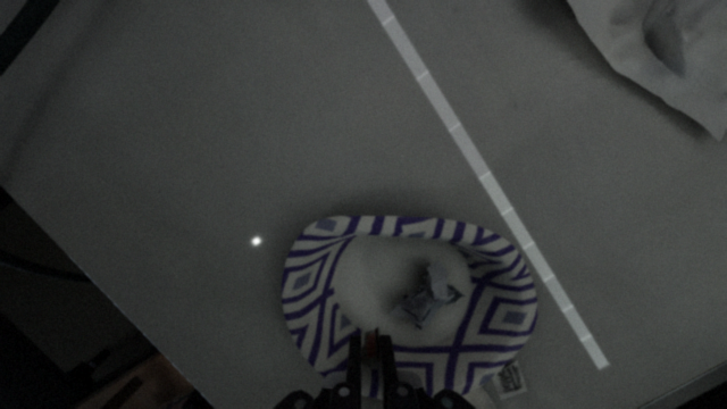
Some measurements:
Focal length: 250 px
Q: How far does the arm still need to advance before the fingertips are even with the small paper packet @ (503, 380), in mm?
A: 39
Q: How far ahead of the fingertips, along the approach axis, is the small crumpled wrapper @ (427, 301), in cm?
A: 1.8
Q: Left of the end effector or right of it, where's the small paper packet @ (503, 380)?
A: right
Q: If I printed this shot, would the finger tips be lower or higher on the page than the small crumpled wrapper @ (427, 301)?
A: lower
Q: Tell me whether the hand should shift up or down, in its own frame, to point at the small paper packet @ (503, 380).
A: down
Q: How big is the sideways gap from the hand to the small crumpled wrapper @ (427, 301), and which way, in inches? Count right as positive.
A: 1.6
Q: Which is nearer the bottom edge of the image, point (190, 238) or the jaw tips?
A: the jaw tips
